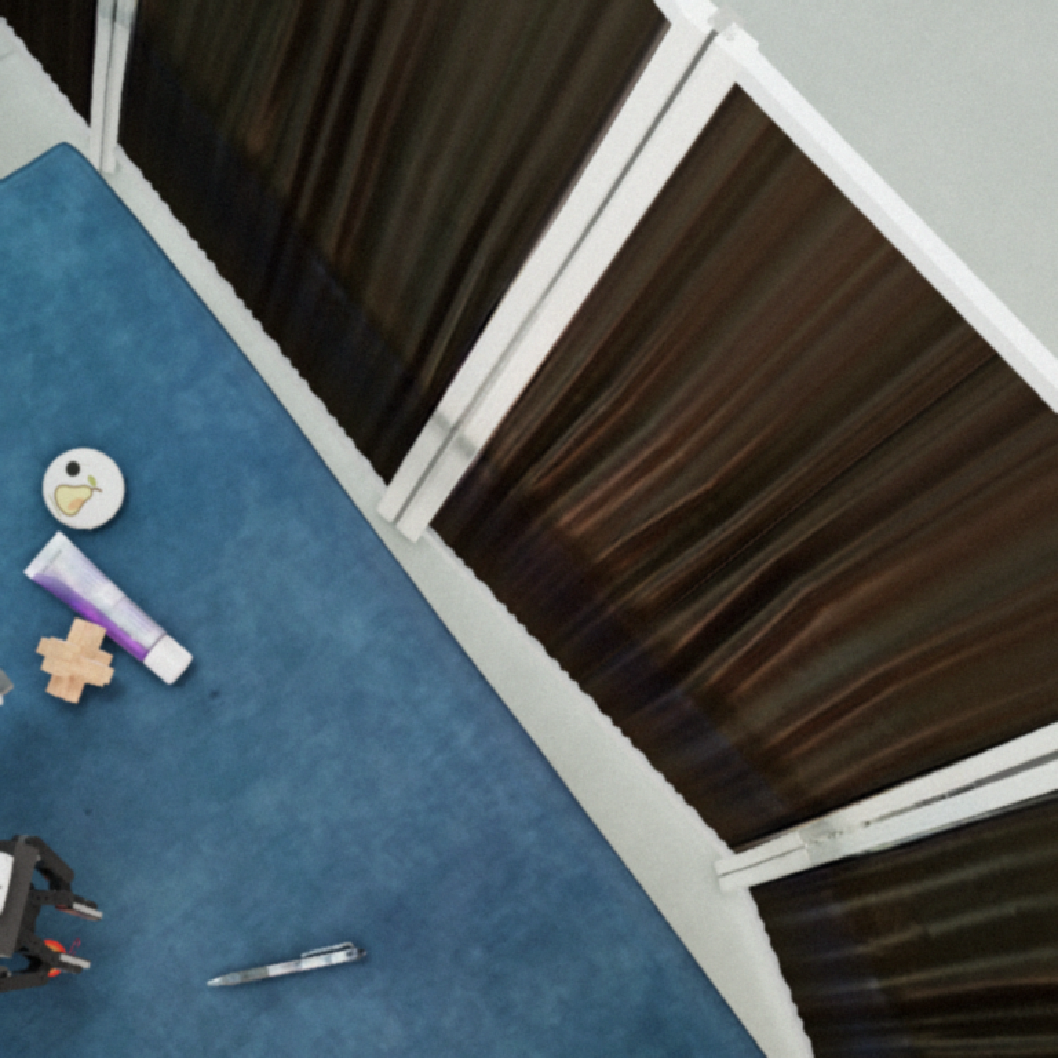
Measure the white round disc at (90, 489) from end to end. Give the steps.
Physical size ≈ 7.1 cm
Endpoints: (43, 489), (123, 489)
Size in pixels = 123 - 43 = 80 px
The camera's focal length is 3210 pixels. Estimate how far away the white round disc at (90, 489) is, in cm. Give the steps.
Distance from the camera = focal length * physical size / size in pixels = 3210 * 7.1 / 80 = 284.9 cm
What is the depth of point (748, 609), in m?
2.843
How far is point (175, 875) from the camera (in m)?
2.833
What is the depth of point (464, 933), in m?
2.863
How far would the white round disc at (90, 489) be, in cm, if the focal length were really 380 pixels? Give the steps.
Distance from the camera = focal length * physical size / size in pixels = 380 * 7.1 / 80 = 33.7 cm
